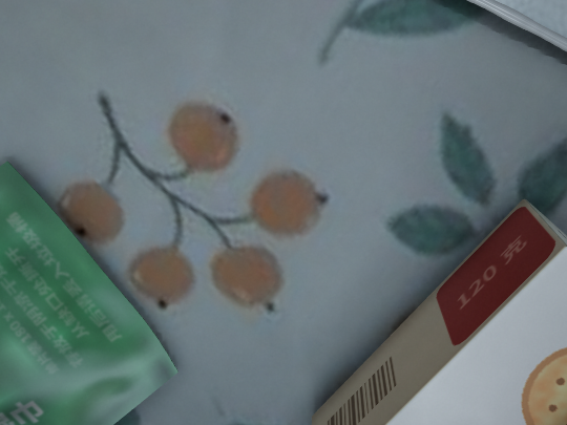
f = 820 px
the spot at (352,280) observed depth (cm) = 25.3
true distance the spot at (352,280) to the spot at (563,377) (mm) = 72
